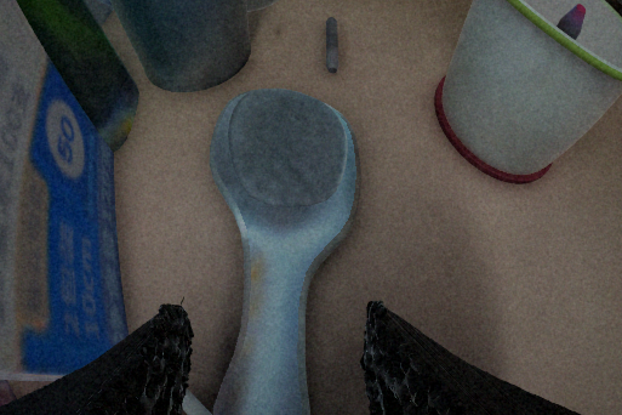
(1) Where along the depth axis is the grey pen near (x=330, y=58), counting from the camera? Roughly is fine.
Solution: 20 cm.
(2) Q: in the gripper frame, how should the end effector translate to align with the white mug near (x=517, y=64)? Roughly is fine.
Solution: Right by 10 cm, then up by 7 cm.
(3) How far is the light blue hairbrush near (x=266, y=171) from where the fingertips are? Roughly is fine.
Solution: 8 cm.
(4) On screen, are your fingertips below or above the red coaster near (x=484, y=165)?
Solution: Below.
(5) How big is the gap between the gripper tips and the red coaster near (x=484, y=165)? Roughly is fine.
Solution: 15 cm.
